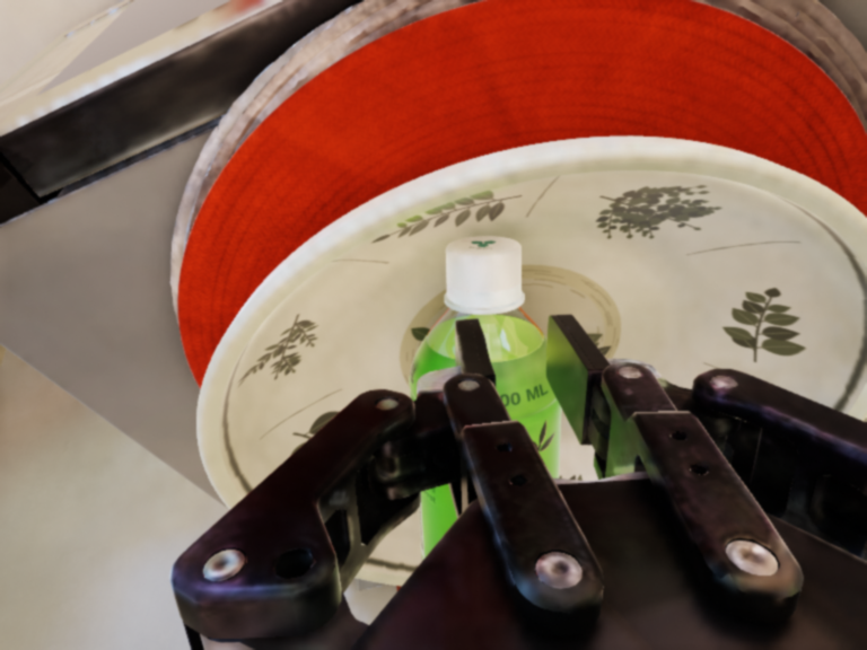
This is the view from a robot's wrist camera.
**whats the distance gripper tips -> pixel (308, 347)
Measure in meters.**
Approximately 0.14 meters.

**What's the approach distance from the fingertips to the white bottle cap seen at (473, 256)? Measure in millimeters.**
Approximately 49 millimeters.

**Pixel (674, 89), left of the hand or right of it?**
It's right for pixel (674, 89).

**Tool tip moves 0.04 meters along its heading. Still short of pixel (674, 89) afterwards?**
Yes.

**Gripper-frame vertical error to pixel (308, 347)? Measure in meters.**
The gripper should go 0.05 meters down.

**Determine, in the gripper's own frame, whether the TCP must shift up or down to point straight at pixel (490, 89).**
Shift up.

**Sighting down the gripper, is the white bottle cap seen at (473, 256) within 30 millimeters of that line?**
Yes.

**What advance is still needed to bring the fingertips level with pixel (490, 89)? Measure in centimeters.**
About 9 centimeters.

